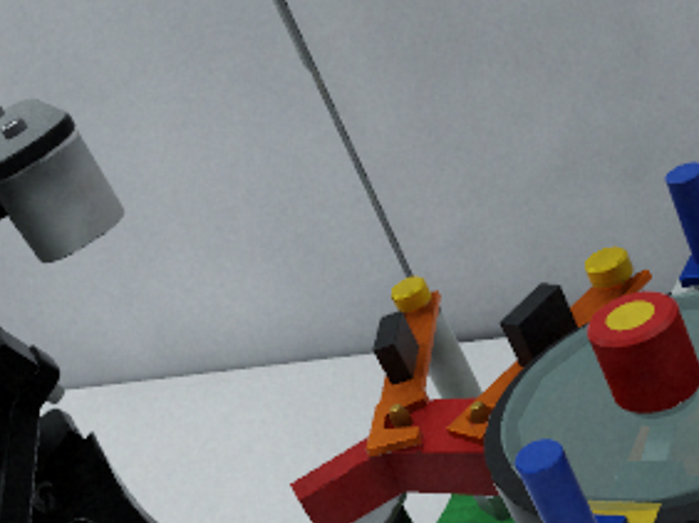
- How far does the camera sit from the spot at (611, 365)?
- ~22.3 cm.
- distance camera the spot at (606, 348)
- ~22.1 cm.
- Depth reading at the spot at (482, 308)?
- ~59.2 cm.
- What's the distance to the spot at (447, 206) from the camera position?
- ~56.3 cm.
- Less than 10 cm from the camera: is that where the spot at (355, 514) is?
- Nope.
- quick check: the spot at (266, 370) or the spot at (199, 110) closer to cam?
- The spot at (199, 110).
